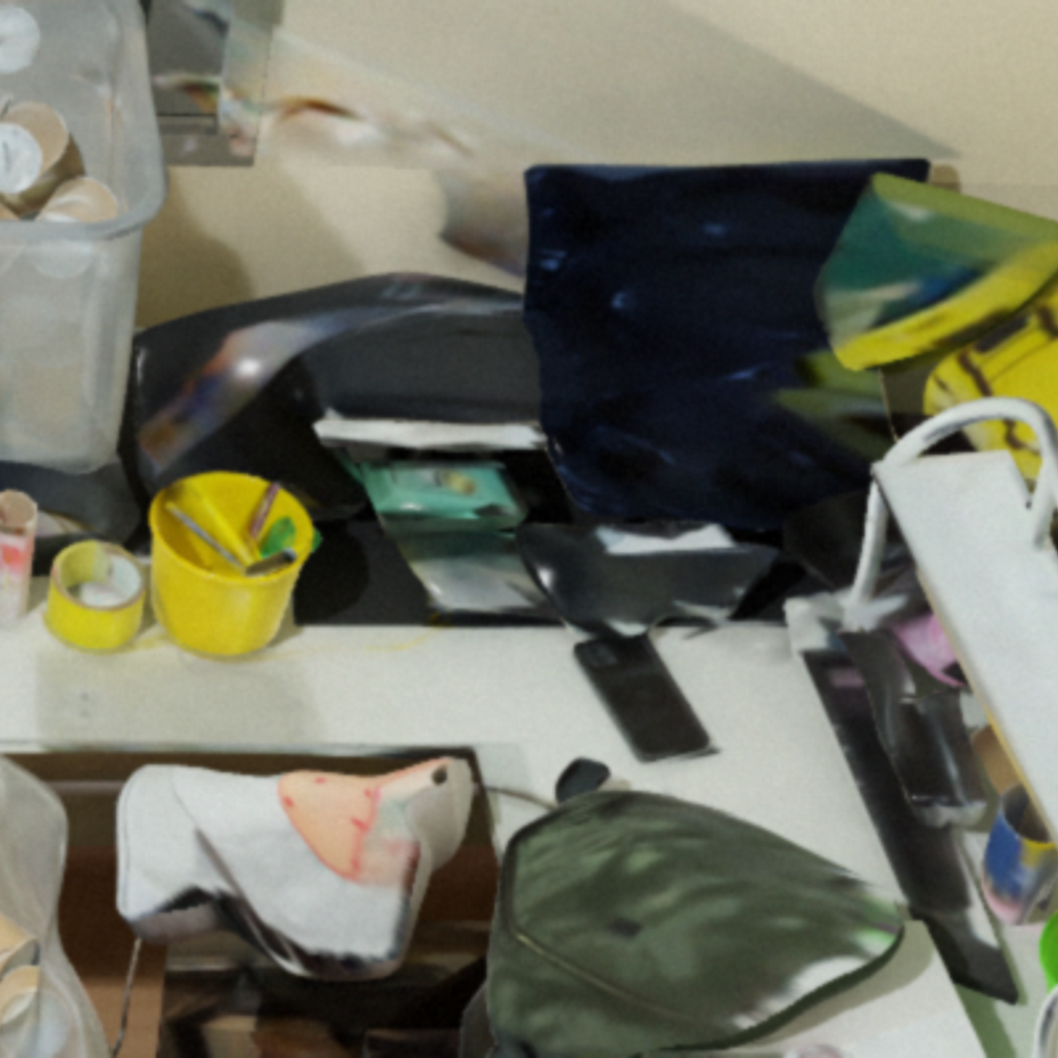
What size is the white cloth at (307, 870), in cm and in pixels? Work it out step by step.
Real size ~ 29.0 cm
Edges: (119, 876), (438, 867)
Size in the image = sqrt((438 - 119)**2 + (876 - 867)**2) = 319 px
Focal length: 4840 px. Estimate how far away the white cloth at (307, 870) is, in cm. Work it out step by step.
Distance = focal length * real size / size in the image = 4840 * 29.0 / 319 = 440.0 cm
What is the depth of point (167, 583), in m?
4.475
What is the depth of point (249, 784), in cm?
432.7
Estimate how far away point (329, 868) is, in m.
4.321
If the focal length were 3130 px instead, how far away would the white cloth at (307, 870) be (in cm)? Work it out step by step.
Distance = focal length * real size / size in the image = 3130 * 29.0 / 319 = 284.5 cm
